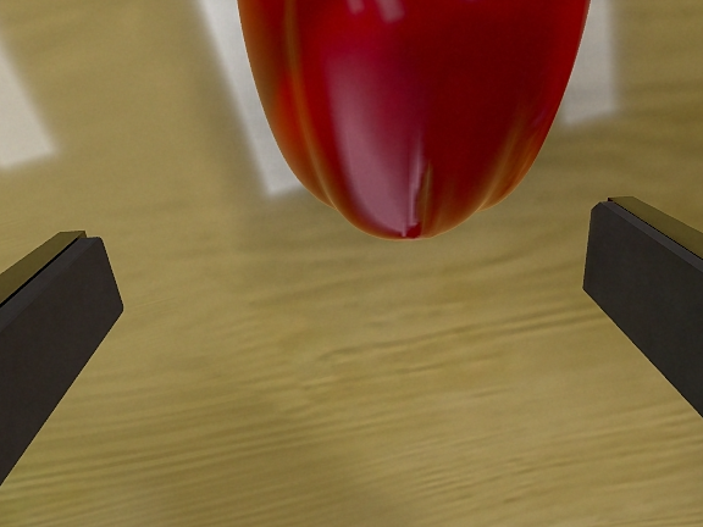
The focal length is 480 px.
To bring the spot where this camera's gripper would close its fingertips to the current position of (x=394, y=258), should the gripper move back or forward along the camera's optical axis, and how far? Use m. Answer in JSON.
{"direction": "forward", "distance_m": 0.104}

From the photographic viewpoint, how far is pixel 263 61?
0.104m

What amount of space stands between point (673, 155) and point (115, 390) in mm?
239

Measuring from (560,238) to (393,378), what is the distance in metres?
0.089

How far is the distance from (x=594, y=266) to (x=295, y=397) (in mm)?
157

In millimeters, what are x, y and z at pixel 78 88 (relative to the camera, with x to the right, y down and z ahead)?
(-90, -58, 158)

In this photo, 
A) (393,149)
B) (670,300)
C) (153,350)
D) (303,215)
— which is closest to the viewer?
(670,300)

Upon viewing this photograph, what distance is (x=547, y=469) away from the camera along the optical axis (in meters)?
0.230

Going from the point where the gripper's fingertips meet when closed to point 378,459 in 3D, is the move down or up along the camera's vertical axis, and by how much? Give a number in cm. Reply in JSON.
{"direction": "down", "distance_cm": 9.3}

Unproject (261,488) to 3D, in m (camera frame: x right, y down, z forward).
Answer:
(-0.043, 0.108, 0.230)

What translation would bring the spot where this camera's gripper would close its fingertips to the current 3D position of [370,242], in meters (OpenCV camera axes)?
(0.007, -0.007, 0.101)

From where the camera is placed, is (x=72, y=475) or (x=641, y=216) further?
(x=72, y=475)

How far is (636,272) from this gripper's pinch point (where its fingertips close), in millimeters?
42

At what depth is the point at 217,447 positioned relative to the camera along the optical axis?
0.219 metres

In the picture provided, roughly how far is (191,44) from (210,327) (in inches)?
4.13

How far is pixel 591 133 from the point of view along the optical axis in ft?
0.550

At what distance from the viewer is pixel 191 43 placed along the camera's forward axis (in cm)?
15.3

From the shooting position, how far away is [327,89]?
89 mm

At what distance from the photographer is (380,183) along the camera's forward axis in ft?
0.335

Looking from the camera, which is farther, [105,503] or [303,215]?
[105,503]

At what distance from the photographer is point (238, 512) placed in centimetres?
23.6

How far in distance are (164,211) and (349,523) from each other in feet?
0.583

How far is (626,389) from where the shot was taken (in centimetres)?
21.3

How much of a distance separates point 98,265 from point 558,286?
0.169 metres

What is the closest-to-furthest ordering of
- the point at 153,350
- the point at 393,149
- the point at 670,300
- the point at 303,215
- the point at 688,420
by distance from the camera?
the point at 670,300, the point at 393,149, the point at 303,215, the point at 153,350, the point at 688,420

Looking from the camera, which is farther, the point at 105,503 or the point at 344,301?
the point at 105,503

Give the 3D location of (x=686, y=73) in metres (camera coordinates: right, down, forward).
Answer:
(0.113, -0.064, 0.161)
